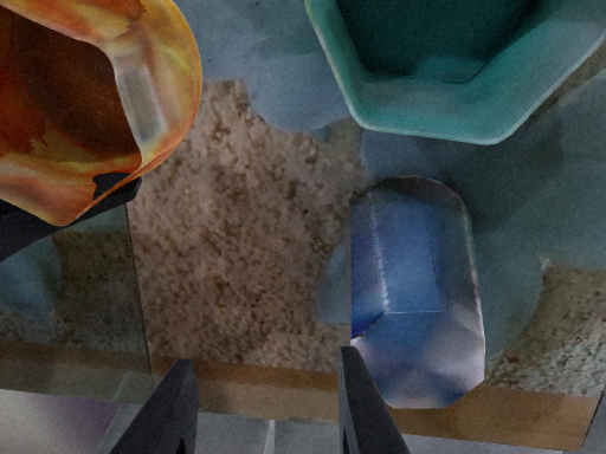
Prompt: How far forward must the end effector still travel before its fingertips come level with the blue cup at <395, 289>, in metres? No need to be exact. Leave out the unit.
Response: 0.10

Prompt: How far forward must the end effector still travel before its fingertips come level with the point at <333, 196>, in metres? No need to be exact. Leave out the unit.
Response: 0.20

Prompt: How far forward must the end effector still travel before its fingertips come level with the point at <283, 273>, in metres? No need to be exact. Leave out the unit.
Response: 0.20

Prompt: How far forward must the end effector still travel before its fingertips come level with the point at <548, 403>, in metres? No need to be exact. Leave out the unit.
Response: 0.16

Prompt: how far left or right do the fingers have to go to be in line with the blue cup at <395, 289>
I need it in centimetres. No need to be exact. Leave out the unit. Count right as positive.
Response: 5

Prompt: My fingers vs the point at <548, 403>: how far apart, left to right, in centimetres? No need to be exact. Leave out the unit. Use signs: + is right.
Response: 19

